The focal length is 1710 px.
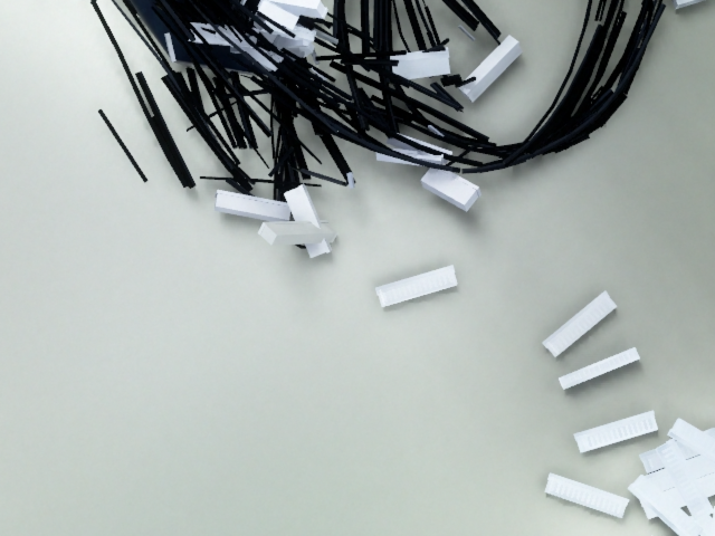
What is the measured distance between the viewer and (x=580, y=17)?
0.670 meters

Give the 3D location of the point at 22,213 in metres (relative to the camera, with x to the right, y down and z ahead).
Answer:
(-0.131, -0.021, 0.668)

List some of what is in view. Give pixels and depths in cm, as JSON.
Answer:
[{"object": "loose white connector", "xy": [684, 434], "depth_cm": 64.1}]

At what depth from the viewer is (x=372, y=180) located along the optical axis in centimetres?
66.5

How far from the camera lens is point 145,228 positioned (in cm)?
66.6

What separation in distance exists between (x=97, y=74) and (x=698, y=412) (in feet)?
0.878

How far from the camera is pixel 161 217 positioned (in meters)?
0.666

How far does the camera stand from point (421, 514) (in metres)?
0.650

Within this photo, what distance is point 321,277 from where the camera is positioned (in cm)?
66.1

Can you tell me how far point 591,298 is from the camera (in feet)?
2.157

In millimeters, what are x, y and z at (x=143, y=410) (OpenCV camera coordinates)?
(-82, 55, 658)

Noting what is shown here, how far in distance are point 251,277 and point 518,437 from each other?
120 mm

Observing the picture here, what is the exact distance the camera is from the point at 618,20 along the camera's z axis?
66.9 cm

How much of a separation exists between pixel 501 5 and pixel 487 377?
0.481 ft

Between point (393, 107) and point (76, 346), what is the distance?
0.153m
